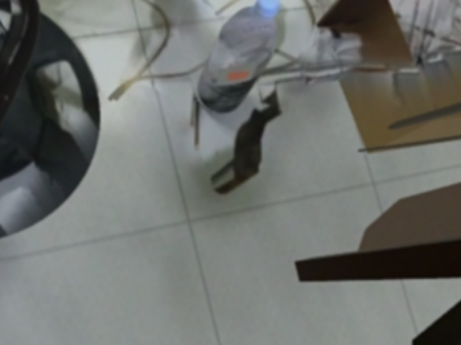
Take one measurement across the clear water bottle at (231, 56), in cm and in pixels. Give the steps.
Actual span: about 8.7 cm
Endpoints: (214, 46), (260, 75)
Span in the image = sqrt((260 - 214)^2 + (75 - 46)^2) = 54 px
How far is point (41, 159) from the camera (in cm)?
79.6
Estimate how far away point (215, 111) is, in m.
0.866
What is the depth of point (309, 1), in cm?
93.7
